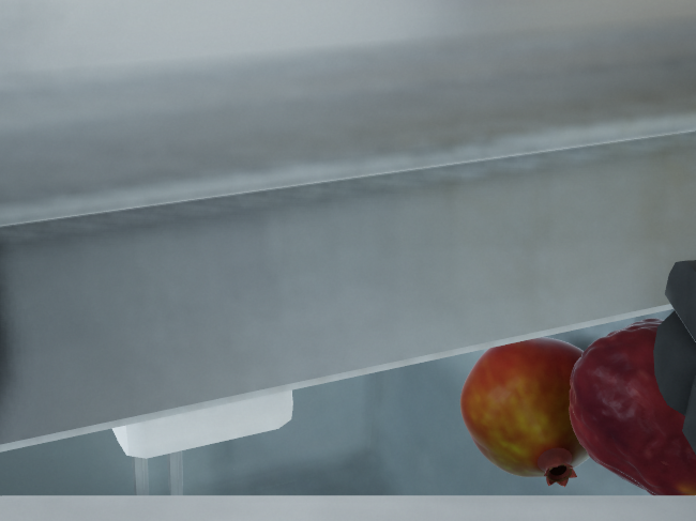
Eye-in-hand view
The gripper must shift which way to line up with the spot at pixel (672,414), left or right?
right
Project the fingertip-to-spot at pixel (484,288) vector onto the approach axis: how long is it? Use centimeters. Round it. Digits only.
3
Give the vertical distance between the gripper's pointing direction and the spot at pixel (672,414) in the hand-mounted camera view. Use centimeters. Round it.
down 18
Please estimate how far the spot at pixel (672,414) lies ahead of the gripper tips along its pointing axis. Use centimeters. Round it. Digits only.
21
